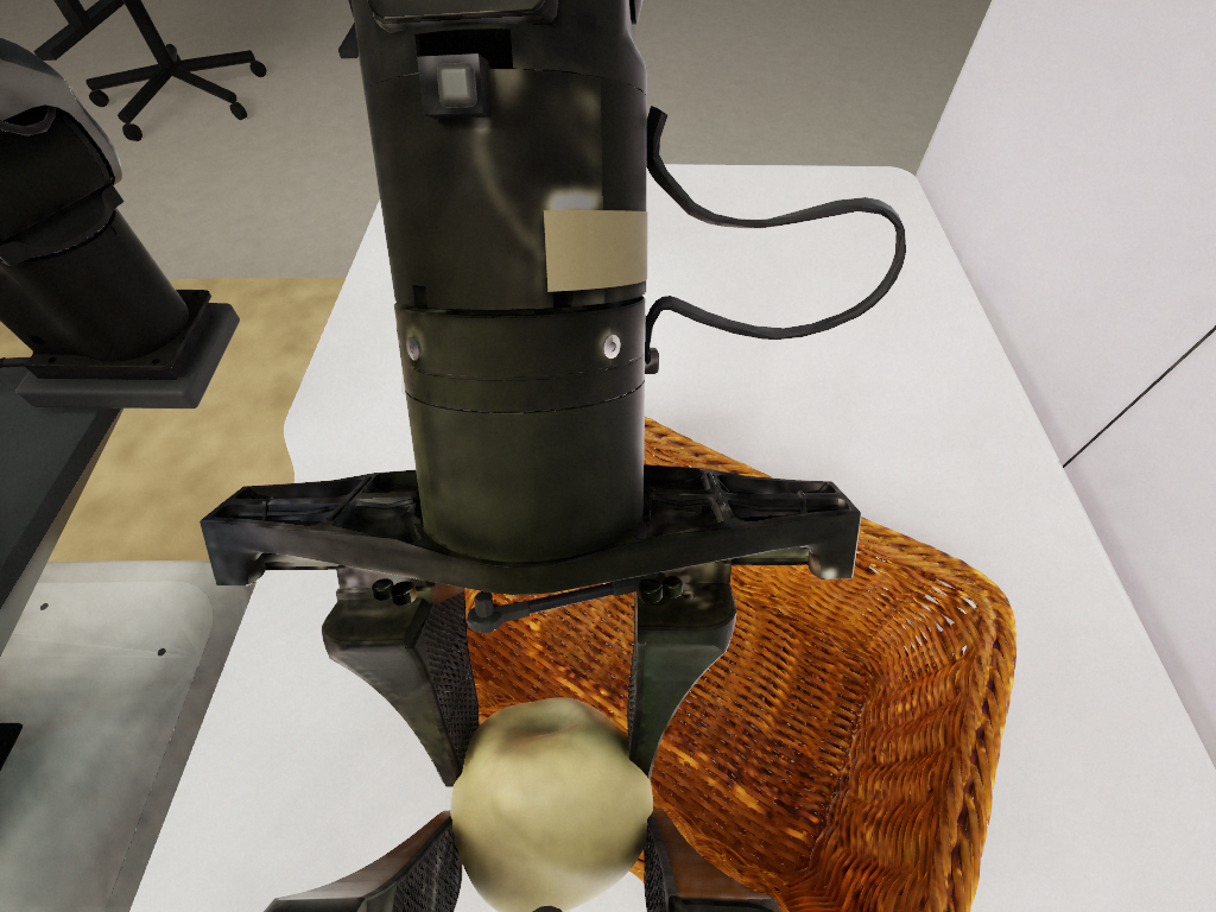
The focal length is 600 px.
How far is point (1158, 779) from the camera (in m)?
0.323
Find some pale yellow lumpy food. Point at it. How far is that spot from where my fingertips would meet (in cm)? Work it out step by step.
Where the fingertips would meet: at (552, 844), depth ~ 18.4 cm
Pale yellow lumpy food: at (530, 773), depth ~ 15.8 cm
Ahead = object depth - fingertip depth = 15.8 - 18.4 = -2.6 cm
Right of the fingertips ~ -0.3 cm
Down from the fingertips ~ -3.6 cm
Distance = sqrt(ahead**2 + right**2 + down**2) = sqrt((-2.6)**2 + (-0.3)**2 + (-3.6)**2) = 4.5 cm
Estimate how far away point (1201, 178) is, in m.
0.350
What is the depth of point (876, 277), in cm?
56.8
